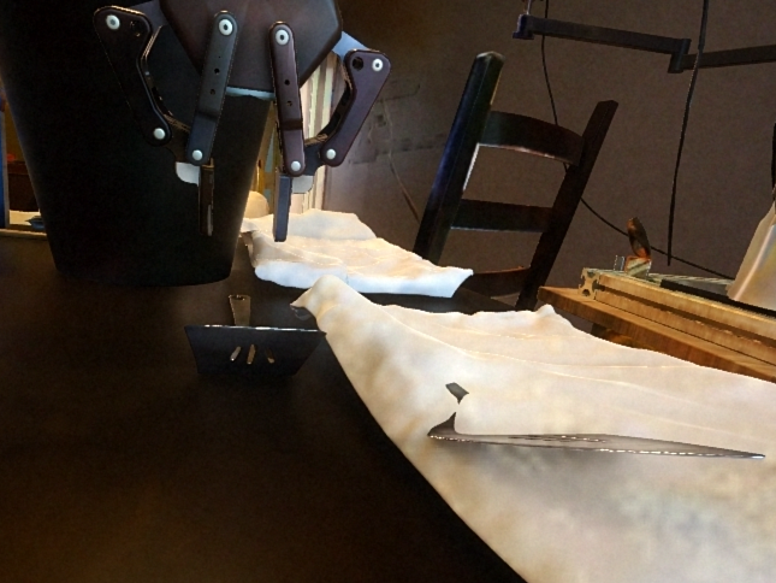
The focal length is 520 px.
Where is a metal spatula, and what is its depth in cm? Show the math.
Pixel: (203, 346)
Opposite edges: (186, 334), (324, 336)
Apparent span = √((324 - 186)² + (336 - 334)²) = 138 px
Real span ≈ 5.3 cm
Depth = focal length · real span / apparent span = 520 · 5.3 / 138 = 20.0 cm
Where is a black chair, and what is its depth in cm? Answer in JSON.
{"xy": [555, 139], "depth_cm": 86.7}
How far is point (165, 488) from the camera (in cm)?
18.1
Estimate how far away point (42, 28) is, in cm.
37.3
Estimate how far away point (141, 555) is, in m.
0.149
